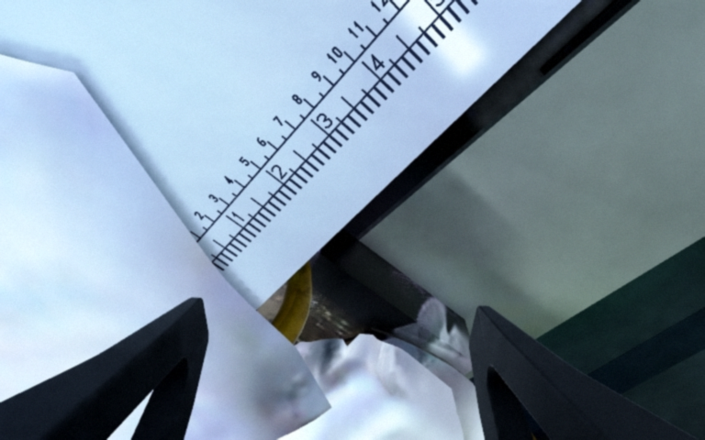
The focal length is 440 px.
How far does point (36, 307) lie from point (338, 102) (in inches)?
6.10

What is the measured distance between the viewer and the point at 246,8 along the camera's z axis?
13.1 cm

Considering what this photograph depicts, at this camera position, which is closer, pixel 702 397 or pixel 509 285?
pixel 509 285

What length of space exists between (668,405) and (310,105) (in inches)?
66.62

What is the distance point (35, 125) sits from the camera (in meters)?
0.146

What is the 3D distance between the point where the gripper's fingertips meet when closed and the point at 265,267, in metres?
0.073

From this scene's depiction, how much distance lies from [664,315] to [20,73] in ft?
4.726

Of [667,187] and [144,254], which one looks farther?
[667,187]

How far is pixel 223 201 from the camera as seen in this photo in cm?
16.4

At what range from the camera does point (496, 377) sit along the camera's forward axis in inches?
4.01

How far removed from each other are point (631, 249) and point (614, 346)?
893 millimetres

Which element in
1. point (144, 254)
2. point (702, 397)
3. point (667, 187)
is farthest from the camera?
point (702, 397)

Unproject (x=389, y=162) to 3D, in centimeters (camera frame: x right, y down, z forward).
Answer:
(1.3, -2.0, 15.6)

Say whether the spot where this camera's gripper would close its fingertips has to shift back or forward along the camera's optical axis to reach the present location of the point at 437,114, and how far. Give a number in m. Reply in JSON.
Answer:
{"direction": "forward", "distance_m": 0.033}

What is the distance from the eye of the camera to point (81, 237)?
0.552ft

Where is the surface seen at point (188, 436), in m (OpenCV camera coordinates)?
(-0.086, 0.114, 0.230)

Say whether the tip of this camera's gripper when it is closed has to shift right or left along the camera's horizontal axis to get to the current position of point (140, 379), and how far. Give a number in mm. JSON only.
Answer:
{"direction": "left", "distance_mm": 35}

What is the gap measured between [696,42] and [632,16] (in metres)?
0.068

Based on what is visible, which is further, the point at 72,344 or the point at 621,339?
the point at 621,339

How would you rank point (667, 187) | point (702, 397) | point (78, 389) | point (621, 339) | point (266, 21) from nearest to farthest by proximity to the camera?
point (78, 389) < point (266, 21) < point (667, 187) < point (621, 339) < point (702, 397)

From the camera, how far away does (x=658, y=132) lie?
449 mm

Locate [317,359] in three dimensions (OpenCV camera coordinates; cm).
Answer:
(-3.3, 13.2, 41.6)

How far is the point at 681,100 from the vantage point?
0.432 metres

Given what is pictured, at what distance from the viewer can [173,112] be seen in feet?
0.484

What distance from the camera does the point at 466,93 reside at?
0.470ft

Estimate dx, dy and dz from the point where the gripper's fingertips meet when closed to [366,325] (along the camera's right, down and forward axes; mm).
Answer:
(19, 90, 368)
